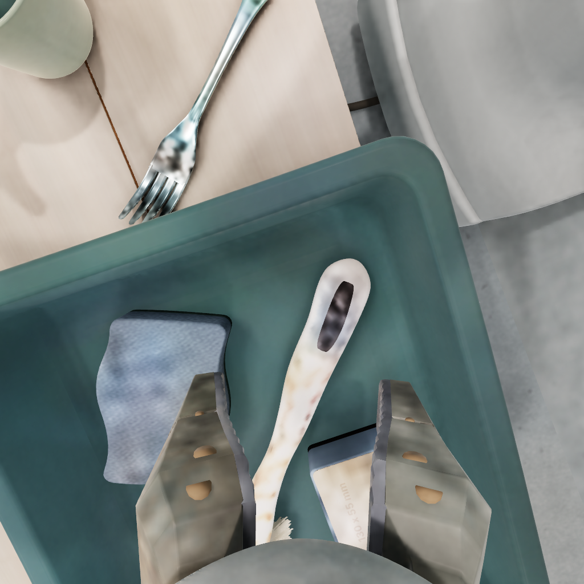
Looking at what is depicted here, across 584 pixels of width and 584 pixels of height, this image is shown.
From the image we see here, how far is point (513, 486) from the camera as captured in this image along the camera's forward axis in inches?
8.35

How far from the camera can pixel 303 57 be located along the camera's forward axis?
241 mm

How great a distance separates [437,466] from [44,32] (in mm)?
250

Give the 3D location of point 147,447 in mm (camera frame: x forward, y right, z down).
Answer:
(246, -90, 98)

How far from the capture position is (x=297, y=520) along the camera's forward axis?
287 millimetres

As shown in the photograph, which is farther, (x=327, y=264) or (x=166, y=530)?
(x=327, y=264)

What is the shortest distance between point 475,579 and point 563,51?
40.2 cm

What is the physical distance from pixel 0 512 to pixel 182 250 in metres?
0.17

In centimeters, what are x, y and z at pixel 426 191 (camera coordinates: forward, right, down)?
(18.6, 6.4, -4.8)

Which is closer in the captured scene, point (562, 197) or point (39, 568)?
point (39, 568)

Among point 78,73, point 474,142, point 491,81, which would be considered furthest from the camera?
point 474,142

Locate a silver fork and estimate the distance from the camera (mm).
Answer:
(181, 165), 245 mm

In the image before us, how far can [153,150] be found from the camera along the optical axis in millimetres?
248

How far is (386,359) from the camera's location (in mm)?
269

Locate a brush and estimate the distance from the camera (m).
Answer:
[332,301], 0.245 m

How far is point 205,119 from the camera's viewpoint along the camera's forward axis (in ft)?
0.81

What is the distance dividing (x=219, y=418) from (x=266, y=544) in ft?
0.21

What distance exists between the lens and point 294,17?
0.24m

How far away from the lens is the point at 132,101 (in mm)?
243
